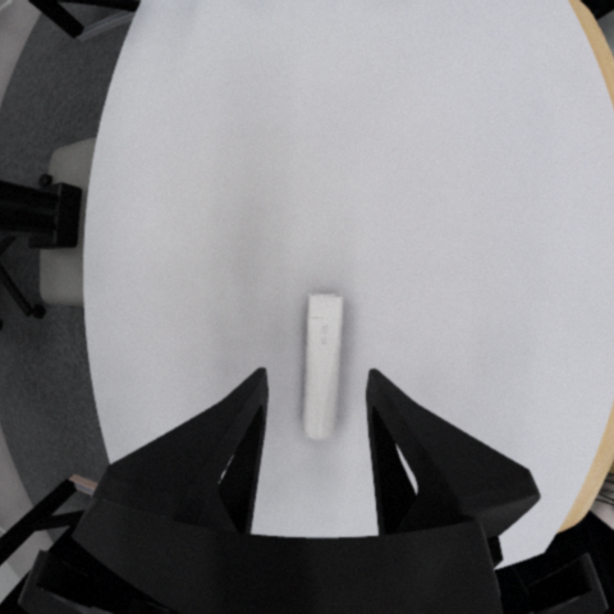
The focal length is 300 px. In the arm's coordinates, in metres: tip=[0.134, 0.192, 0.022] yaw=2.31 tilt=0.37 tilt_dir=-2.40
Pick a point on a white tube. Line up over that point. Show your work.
White tube: pixel (320, 322)
Where the gripper would land: (316, 348)
Gap right in the picture ≈ 0.002 m
Gap up in the picture ≈ 0.014 m
Picture right, in the arm's axes = (cos(yaw), sin(yaw)) = (cos(2.31), sin(2.31)) = (-0.674, 0.739)
Picture up, in the arm's axes = (-sin(yaw), cos(yaw)) = (-0.739, -0.674)
Move = gap right × picture right + gap up × picture up = 0.002 × (-0.674, 0.739) + 0.014 × (-0.739, -0.674) = (-0.012, -0.008) m
New position = tip + move = (0.134, 0.192) + (-0.012, -0.008) = (0.122, 0.184) m
Length of the move = √((-0.012)² + (-0.008)²) = 0.014 m
Lined up to begin with (within 0.02 m)? 0.014 < 0.02, so yes
